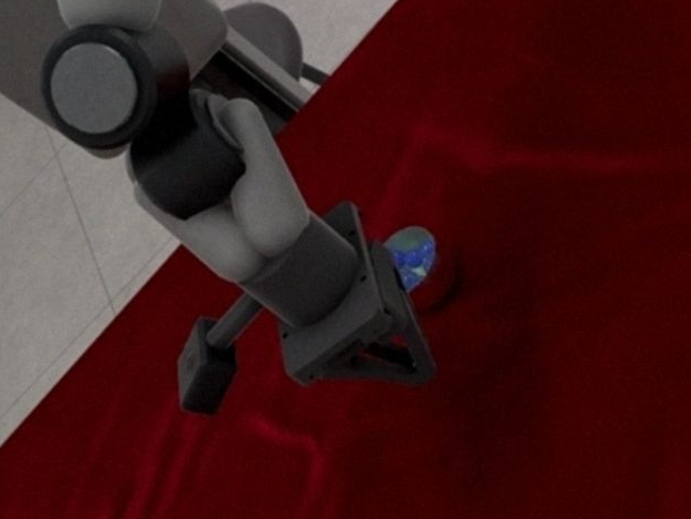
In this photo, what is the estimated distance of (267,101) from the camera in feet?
4.00

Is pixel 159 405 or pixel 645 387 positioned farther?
pixel 159 405

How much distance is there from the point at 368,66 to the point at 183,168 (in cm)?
40.8

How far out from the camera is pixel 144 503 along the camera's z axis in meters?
0.95

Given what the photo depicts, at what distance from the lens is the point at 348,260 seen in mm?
681

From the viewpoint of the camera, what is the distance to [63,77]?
611 mm

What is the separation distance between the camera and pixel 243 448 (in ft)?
2.96

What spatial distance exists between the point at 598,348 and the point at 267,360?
0.28 m

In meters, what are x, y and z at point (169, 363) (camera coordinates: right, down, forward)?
(-0.143, 0.085, 1.005)

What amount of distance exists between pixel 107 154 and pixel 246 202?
0.44 m

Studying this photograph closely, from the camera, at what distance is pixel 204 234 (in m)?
0.66

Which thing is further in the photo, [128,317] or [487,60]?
[128,317]

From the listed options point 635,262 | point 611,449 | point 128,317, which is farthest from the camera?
point 128,317

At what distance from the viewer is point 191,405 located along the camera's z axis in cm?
71.8

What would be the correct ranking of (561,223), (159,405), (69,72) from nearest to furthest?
(69,72), (561,223), (159,405)

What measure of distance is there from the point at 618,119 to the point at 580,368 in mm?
175

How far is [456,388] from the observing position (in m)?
0.80

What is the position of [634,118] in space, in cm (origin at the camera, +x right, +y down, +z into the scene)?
(18.6, -9.1, 80.9)

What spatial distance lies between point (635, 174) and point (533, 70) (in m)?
0.14

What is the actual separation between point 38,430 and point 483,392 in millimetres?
468

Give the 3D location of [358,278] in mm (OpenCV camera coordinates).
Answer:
(7, 11, 679)

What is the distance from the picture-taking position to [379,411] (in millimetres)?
833

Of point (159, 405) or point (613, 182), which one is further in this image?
point (159, 405)
